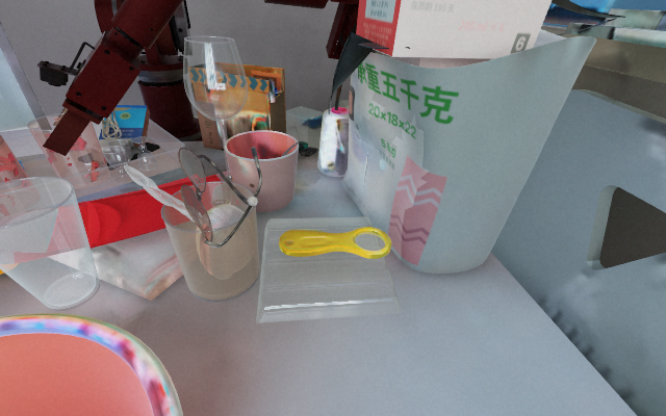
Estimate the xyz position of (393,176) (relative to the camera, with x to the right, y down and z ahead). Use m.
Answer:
(0.070, -0.036, 0.344)

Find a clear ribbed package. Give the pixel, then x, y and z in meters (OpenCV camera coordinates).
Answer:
[298,287], at (-0.034, 0.079, 0.296)

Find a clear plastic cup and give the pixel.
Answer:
(59, 242)

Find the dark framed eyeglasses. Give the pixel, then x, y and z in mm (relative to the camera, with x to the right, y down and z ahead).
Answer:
(195, 167), at (-139, -40, 302)

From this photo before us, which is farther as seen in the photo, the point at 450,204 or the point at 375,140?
the point at 375,140

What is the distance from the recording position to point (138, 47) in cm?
39.3

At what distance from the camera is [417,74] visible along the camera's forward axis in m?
0.246

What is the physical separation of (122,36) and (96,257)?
274 millimetres

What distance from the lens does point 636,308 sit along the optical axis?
276 mm

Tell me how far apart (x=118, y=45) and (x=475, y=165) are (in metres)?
0.446

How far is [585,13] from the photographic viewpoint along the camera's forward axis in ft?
0.982

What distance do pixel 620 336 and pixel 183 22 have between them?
2.710ft

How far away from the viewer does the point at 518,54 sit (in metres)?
0.233

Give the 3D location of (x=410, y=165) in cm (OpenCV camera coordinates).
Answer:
(8.0, -4.4, 31.0)

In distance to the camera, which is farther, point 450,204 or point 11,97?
point 11,97

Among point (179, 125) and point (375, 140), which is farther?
point (179, 125)

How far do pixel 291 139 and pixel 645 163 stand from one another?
38.5cm

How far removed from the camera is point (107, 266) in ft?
0.998

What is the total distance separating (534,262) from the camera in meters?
0.378

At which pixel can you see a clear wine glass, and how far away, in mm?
[215, 59], 355 mm

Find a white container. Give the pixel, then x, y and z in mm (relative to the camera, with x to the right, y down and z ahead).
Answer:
(472,124), at (118, -70, 252)

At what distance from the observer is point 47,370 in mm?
155
